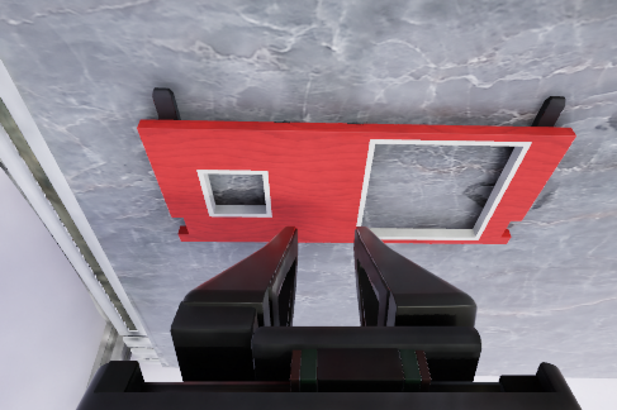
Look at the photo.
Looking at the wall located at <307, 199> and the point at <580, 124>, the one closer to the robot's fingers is the wall located at <307, 199>.
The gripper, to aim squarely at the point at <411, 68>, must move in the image up.
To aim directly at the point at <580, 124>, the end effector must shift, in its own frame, up.
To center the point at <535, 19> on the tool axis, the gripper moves 0.077 m to the right and 0.087 m up.
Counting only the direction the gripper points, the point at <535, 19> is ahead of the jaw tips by 0.017 m.
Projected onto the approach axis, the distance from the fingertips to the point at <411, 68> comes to 0.024 m.
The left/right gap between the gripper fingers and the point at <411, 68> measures 0.034 m to the right.
